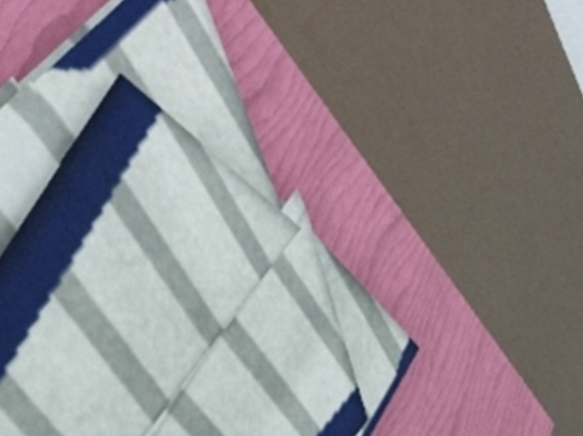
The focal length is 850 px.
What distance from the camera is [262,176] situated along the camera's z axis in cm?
24.4

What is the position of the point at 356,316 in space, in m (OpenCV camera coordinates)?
(0.021, 0.032, 0.277)

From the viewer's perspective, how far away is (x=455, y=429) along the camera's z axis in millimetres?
340

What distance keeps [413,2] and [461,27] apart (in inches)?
2.02

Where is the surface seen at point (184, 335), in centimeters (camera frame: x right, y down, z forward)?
(-2.7, 3.0, 21.5)

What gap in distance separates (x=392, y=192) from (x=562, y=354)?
0.242 m

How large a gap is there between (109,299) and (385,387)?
124mm

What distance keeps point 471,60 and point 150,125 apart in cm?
37.3

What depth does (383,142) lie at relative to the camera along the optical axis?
0.473 meters

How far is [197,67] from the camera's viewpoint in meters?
0.226

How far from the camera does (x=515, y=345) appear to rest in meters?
0.585

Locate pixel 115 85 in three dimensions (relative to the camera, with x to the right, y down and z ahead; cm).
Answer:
(-4.2, -3.2, 20.1)

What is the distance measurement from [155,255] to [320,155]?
8.7 cm

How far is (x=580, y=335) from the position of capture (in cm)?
66.2

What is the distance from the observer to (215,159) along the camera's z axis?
0.735 ft

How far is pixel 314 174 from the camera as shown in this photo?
0.276 meters

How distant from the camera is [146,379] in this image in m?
0.205
